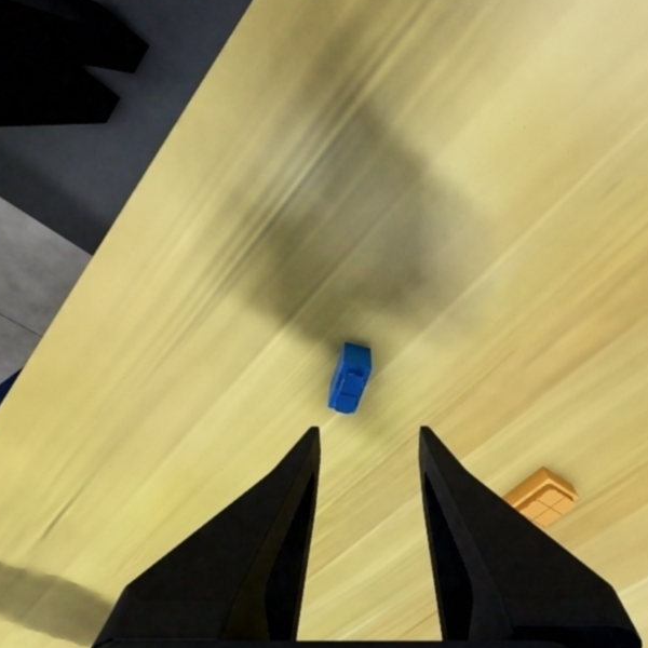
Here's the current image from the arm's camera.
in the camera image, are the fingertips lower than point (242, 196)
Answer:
yes
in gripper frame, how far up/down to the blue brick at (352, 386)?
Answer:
1.8 centimetres down
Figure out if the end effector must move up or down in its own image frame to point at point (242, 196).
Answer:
up
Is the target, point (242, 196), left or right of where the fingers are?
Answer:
left
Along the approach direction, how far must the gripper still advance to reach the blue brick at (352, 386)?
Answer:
5.7 centimetres
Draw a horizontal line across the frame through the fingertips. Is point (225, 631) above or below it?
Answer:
below
